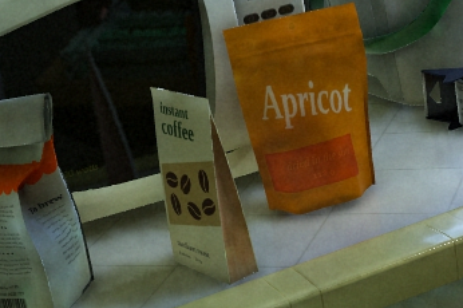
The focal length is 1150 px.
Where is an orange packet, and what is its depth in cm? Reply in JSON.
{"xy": [291, 66], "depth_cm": 105.6}
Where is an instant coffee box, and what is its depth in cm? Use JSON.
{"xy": [197, 202], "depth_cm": 95.9}
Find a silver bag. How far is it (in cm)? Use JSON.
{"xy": [16, 200], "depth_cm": 95.6}
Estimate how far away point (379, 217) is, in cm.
102.9
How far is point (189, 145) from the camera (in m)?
0.950
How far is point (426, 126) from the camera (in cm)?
124.2
